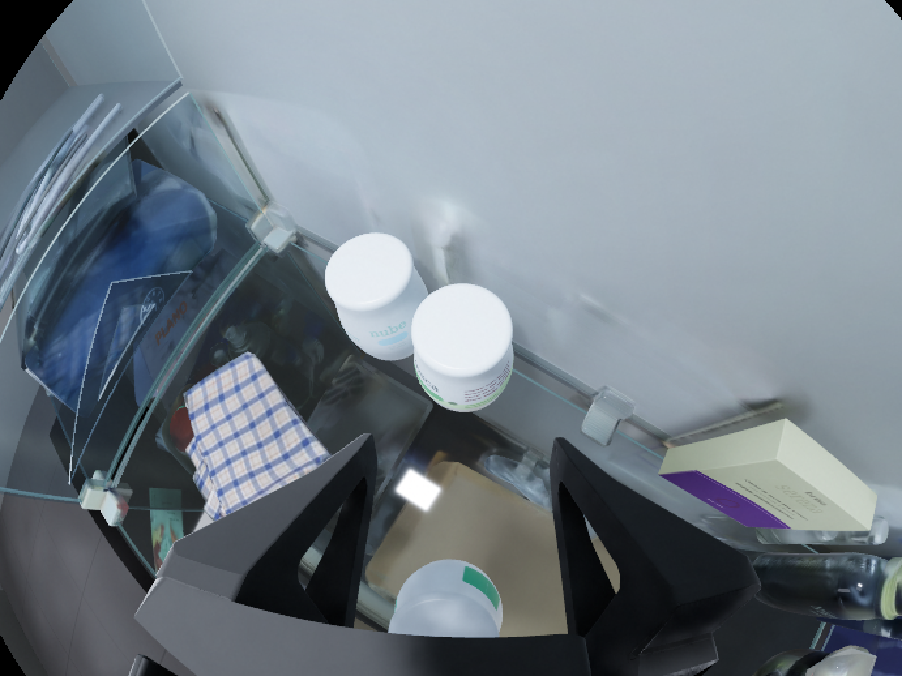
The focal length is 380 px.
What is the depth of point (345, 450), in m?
0.100
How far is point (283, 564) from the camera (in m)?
0.056
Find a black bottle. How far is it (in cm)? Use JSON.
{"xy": [821, 583], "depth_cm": 13.1}
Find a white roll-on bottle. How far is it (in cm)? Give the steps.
Location: (462, 320)
Opposite edges: (413, 346), (512, 346)
Size in pixels = 512 - 413 = 99 px
True size ≈ 4.4 cm
Distance from the camera = focal length * true size / size in pixels = 380 * 4.4 / 99 = 16.9 cm
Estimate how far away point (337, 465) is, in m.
0.090
